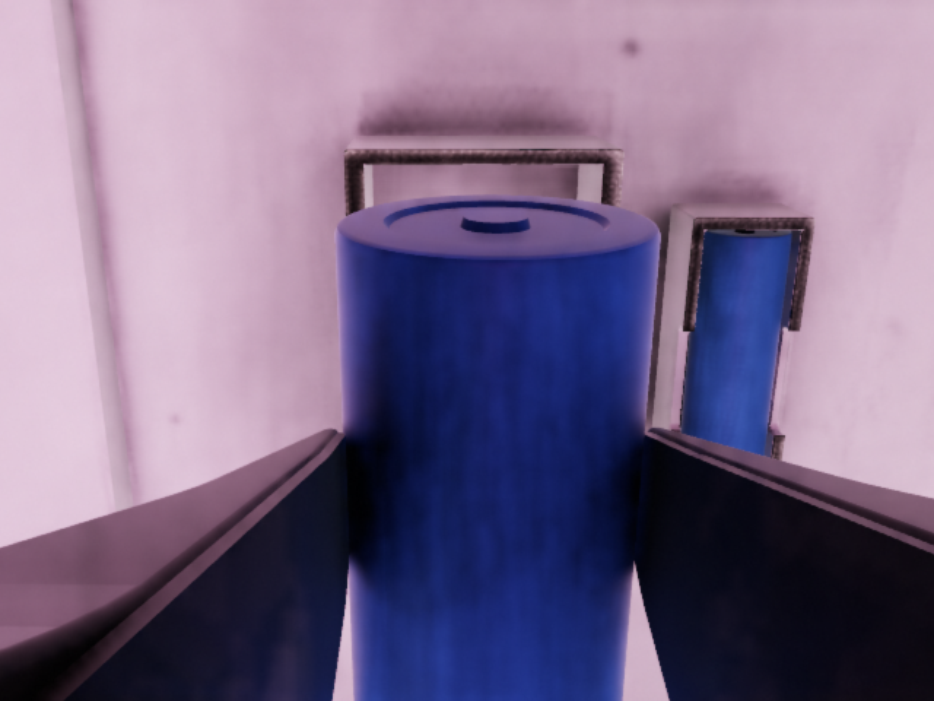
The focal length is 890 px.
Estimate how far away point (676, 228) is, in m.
0.15
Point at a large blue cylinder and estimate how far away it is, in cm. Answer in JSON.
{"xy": [488, 320], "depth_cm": 7.6}
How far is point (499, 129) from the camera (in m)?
0.14
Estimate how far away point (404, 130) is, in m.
0.14
